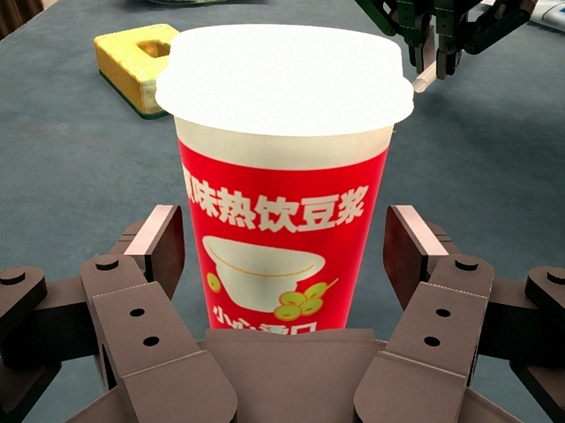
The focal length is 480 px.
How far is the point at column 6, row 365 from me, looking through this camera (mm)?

104 millimeters.

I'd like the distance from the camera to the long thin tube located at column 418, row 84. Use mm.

382 millimeters.

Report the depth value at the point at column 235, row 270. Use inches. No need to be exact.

6 inches.

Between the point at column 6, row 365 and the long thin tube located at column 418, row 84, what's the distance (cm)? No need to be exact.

35 centimeters.

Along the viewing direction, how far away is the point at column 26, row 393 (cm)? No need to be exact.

10 centimeters.

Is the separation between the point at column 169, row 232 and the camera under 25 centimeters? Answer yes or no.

Yes.

